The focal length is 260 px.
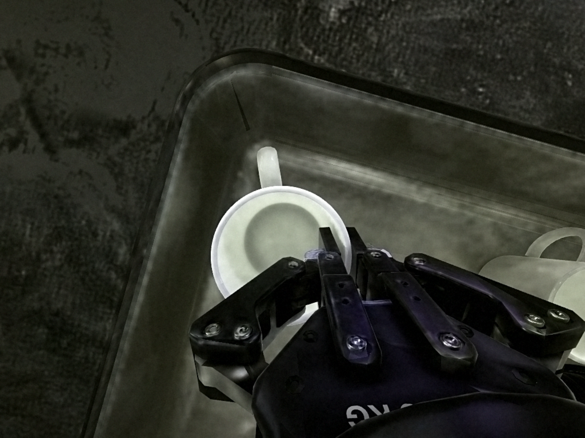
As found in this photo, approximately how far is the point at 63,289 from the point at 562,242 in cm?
45.0

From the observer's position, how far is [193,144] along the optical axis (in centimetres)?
16.7

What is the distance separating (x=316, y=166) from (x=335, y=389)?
0.786 ft

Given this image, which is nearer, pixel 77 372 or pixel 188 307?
pixel 77 372

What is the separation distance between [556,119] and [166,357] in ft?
1.050

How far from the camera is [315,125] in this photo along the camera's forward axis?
0.695 ft

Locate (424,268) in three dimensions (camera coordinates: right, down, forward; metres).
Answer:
(0.058, 0.022, 0.115)

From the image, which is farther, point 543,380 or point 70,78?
point 70,78

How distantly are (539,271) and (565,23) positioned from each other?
18.3cm

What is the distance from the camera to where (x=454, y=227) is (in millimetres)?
287

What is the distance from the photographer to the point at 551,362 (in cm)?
7.9

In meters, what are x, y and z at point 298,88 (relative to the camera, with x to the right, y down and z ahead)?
(0.004, -0.083, 0.164)

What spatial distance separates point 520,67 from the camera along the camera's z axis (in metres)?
0.144

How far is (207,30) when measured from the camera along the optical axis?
0.463 ft

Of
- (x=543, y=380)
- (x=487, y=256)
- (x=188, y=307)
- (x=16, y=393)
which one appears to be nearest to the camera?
(x=543, y=380)

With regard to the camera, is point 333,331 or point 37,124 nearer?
point 333,331

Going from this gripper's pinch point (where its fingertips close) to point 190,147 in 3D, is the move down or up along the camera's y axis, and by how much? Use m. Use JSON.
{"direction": "up", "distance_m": 0.060}

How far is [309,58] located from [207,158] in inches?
3.93

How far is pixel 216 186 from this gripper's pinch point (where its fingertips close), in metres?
0.121

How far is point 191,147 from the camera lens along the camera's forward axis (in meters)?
0.165

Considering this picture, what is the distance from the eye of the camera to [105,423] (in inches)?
6.04

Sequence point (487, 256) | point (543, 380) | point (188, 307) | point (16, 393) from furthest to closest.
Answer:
point (487, 256)
point (188, 307)
point (16, 393)
point (543, 380)

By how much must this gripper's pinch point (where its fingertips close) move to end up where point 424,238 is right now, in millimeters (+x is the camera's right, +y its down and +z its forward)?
(119, 7, 117)

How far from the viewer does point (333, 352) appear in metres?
0.077

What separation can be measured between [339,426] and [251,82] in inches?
7.01

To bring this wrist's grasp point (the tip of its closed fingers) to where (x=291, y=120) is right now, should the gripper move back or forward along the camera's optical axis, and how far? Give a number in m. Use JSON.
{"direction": "forward", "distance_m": 0.043}

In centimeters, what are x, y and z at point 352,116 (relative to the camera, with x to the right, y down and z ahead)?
(4.2, -7.2, 18.0)
